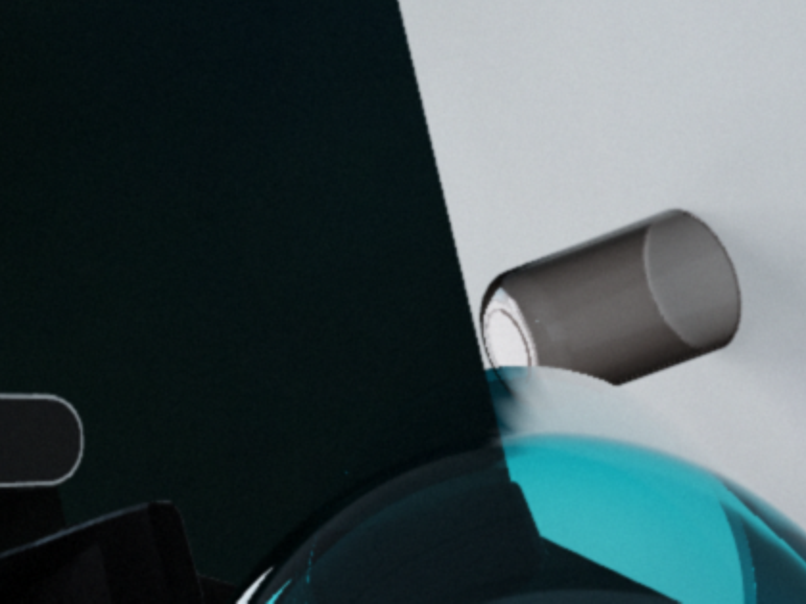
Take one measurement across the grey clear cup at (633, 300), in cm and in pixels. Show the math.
Actual size ≈ 11.6 cm
Endpoints: (486, 354), (732, 265)
Apparent size = sqrt((732 - 486)^2 + (354 - 265)^2) = 262 px
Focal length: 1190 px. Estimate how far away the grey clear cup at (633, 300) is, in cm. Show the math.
Distance = focal length * actual size / apparent size = 1190 * 11.6 / 262 = 52.7 cm
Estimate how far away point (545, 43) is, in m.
0.62
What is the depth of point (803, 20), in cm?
45.7
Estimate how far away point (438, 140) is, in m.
0.75
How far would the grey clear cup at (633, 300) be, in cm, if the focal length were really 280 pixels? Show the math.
Distance = focal length * actual size / apparent size = 280 * 11.6 / 262 = 12.4 cm
